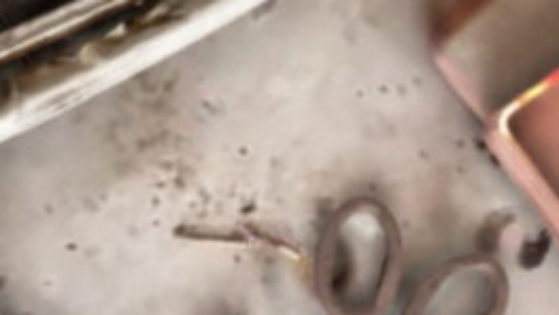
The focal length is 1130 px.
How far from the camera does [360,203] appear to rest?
1.182 ft

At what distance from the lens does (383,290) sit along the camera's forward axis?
1.169 feet

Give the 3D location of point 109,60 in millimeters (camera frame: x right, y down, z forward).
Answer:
(-48, -28, 321)

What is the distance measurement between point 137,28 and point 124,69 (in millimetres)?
12

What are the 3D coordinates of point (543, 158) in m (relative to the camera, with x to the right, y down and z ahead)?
(0.086, 0.000, 0.372)

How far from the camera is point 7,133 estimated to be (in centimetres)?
31.9

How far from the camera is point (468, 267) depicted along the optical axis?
14.21 inches

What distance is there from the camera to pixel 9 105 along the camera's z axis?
31.8 cm

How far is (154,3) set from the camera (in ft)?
1.099

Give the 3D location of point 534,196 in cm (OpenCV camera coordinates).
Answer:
(8.0, 1.2, 35.9)

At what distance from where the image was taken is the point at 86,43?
0.332m

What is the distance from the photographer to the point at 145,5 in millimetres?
335

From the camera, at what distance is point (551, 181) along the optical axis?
37.1cm
